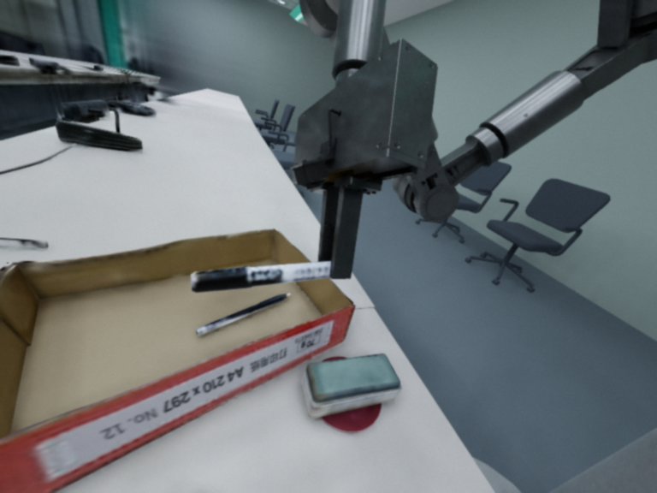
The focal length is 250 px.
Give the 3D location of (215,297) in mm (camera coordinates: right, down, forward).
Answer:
(-173, 78, 381)

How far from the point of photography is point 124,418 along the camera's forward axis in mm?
195

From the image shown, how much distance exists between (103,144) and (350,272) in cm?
103.3

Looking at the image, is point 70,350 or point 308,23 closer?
point 70,350

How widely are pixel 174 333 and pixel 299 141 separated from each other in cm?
28.6

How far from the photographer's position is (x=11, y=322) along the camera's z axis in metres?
0.247

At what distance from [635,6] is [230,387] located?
70.4 centimetres

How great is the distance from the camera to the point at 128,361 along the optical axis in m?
0.273

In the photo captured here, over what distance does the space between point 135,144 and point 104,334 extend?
0.841 metres

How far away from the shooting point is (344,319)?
0.338 metres

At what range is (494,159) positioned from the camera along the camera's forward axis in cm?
42.1

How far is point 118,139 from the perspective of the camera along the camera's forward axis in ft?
2.762

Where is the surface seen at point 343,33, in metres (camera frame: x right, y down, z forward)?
(0.014, -0.200, 0.235)

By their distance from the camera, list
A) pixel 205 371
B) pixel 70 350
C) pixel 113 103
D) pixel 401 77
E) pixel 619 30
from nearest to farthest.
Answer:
pixel 401 77 < pixel 205 371 < pixel 70 350 < pixel 619 30 < pixel 113 103

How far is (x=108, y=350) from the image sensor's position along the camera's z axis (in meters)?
0.278

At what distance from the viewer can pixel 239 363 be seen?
0.251 metres

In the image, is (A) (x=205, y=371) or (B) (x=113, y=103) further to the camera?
(B) (x=113, y=103)

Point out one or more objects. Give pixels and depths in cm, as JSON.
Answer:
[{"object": "slim pen", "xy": [242, 312], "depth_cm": 35.4}, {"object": "red round coaster", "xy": [364, 421], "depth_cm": 27.5}, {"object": "green eraser", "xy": [348, 378], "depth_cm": 27.9}]
